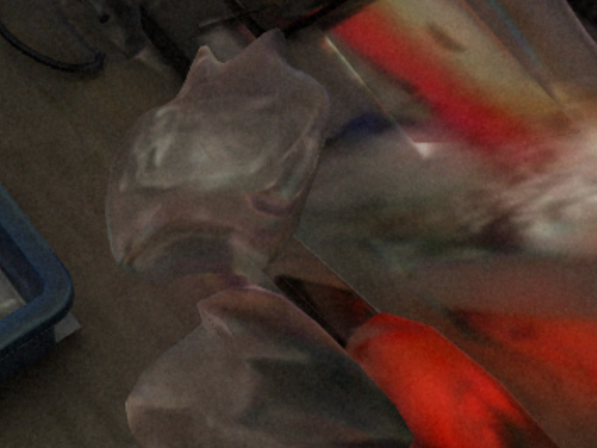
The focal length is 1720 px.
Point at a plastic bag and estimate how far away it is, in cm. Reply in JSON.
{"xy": [248, 182], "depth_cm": 91.3}
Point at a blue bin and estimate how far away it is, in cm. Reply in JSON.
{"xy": [21, 267], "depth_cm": 95.7}
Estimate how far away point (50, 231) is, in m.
1.032
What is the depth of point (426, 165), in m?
1.053
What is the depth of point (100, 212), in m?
1.038
